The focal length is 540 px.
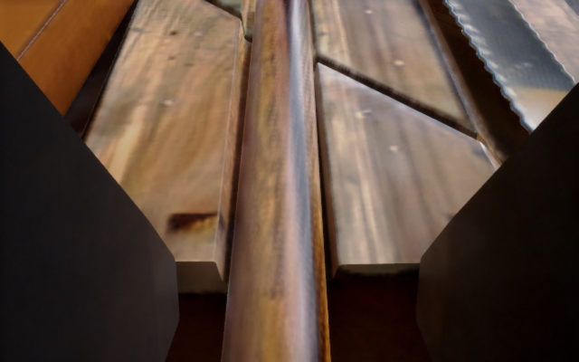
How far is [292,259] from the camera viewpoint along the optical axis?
0.10 metres

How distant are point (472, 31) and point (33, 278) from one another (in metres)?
0.14

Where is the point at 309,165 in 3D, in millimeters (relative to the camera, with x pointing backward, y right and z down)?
(-119, 4, -3)

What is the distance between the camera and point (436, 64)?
15.0 cm

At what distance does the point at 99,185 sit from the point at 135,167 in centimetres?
6.3

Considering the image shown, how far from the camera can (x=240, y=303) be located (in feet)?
0.30

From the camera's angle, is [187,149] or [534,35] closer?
[187,149]

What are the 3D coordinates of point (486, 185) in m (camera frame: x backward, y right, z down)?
(-0.060, 0.022, 0.000)

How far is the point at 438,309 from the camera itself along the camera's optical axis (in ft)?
0.25

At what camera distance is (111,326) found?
0.06 metres

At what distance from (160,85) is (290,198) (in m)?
0.05

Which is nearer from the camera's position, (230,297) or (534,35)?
(230,297)

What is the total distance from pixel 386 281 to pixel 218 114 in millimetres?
57

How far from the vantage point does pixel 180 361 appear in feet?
0.40

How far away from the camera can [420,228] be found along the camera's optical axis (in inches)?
4.18

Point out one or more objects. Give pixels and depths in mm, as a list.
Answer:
- wooden strip (280, 256): 99 mm

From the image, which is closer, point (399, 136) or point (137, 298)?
point (137, 298)

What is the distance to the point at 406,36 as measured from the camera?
0.16 m
